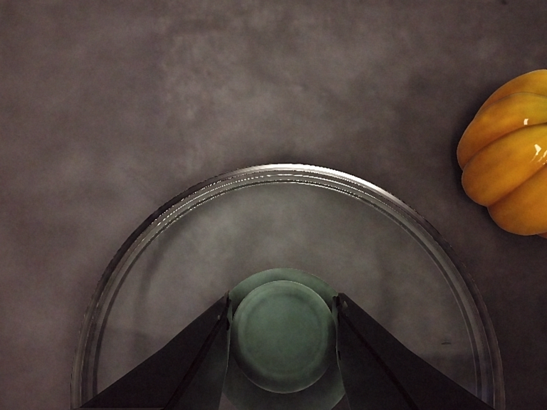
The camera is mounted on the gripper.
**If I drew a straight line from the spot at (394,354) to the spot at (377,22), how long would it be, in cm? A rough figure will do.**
24 centimeters.

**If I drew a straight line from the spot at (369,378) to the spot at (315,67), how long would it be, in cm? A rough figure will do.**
20 centimeters.

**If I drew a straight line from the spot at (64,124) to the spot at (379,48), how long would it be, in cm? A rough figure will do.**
21 centimeters.

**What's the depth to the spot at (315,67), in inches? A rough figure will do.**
9 inches.

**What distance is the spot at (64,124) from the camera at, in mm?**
225 millimeters.

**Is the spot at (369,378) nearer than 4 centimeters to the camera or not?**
No.

